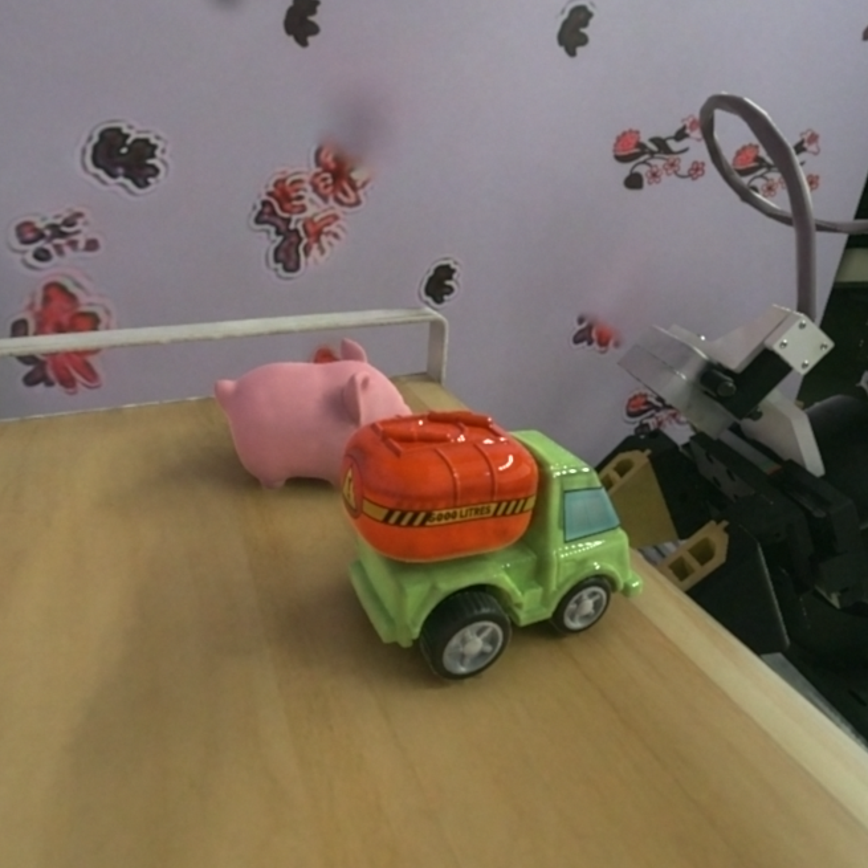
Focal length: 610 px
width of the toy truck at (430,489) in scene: 0.045m
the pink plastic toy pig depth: 0.137m
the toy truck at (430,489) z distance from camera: 0.085m
